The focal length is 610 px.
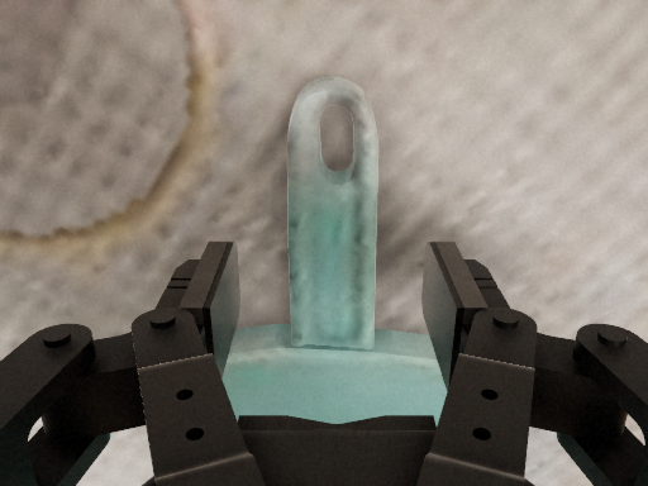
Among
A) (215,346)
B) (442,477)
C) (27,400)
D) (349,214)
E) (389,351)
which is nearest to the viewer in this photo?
(442,477)

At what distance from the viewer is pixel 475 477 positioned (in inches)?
2.86

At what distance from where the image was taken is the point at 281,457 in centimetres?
8.7

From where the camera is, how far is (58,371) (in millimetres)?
104

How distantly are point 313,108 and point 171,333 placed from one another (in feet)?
0.20

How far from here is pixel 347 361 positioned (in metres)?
0.19

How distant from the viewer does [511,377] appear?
0.09 m

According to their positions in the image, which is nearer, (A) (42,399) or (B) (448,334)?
(A) (42,399)

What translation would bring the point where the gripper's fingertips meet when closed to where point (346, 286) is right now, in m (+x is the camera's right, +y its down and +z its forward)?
(0.004, 0.003, 0.012)

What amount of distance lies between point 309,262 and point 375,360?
1.57 inches

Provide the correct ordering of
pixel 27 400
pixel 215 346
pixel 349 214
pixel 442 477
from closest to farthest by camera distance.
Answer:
pixel 442 477
pixel 27 400
pixel 215 346
pixel 349 214

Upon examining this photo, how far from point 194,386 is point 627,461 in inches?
3.14

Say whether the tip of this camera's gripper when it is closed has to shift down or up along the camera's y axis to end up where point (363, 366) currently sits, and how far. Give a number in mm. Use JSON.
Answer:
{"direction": "down", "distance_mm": 28}

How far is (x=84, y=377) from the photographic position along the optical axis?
0.11 meters

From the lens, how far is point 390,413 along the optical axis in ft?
0.65

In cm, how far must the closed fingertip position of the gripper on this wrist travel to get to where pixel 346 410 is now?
5.9

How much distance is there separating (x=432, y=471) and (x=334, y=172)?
0.324ft

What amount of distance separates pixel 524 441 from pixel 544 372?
0.04 meters

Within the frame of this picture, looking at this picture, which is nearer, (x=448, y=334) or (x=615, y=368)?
(x=615, y=368)

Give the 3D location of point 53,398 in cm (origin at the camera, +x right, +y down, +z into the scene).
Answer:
(-4.6, 2.6, 10.3)

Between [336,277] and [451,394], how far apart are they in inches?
3.24

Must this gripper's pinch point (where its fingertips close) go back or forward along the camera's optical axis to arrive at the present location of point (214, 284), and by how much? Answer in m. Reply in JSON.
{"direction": "back", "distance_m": 0.025}

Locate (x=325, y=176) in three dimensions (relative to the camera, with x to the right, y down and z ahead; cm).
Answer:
(0.0, -1.7, 15.5)

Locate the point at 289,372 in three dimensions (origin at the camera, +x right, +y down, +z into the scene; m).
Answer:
(-0.011, 0.040, 0.189)

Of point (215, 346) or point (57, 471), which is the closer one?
point (57, 471)

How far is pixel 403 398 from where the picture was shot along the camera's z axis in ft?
0.64

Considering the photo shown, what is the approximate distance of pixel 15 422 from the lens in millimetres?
94
